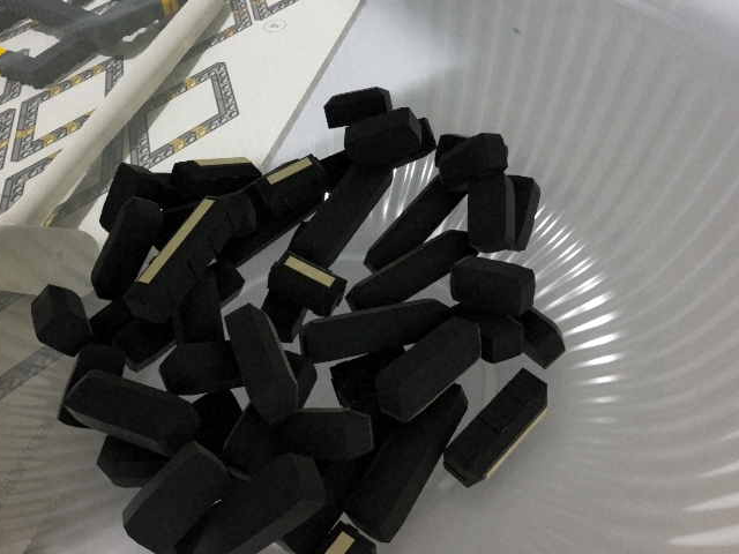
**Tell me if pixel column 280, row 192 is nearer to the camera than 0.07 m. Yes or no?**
No.

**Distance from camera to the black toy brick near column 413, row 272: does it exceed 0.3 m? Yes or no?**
No.

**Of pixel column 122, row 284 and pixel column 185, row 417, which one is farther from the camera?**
pixel column 122, row 284

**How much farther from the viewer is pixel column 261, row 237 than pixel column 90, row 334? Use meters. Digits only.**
0.023

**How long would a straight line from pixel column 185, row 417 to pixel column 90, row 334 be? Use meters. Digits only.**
0.031

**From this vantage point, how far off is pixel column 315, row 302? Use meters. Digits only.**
0.123

